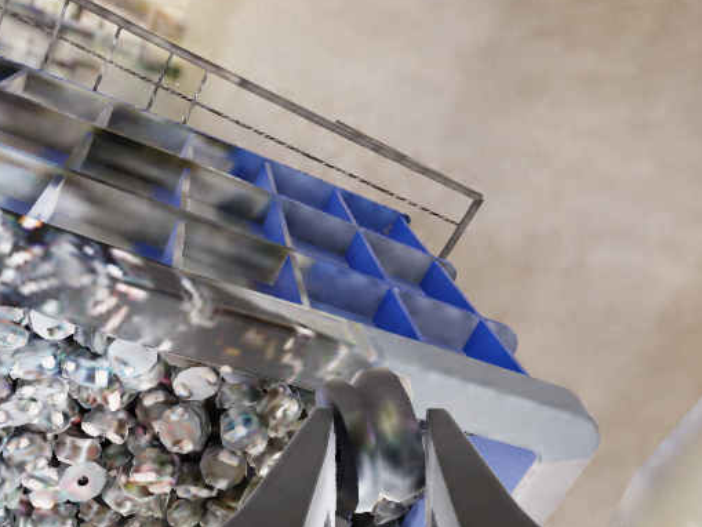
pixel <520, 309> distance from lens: 102.9 cm
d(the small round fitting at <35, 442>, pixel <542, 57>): 73.1 cm
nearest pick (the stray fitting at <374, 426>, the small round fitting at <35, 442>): the stray fitting
